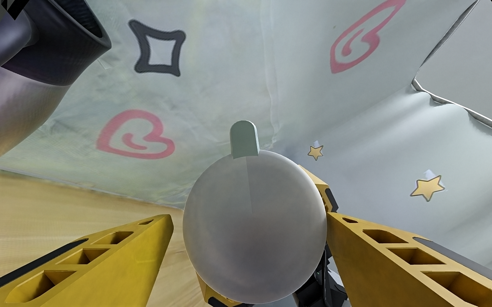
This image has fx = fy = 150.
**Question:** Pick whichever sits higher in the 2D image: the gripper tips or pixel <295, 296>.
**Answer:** The gripper tips are higher in the 2D image.

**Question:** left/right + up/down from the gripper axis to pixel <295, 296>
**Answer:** The gripper is lined up with pixel <295, 296> once it moves 2.9 in to the right and 8.2 in down.

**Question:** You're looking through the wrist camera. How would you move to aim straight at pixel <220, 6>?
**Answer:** To aim the arm at pixel <220, 6>, jog it 1.3 in to the left and 6.7 in up.

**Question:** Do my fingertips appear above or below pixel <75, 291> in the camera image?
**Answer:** In the camera image, the fingertips are above pixel <75, 291>.

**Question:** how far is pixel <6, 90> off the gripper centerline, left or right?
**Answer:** The left/right gap between the gripper fingers and pixel <6, 90> measures 5.4 in to the left.

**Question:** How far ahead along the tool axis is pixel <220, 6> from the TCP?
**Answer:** The forward distance from the fingertips along the gripper's axis to pixel <220, 6> is 6.8 in.

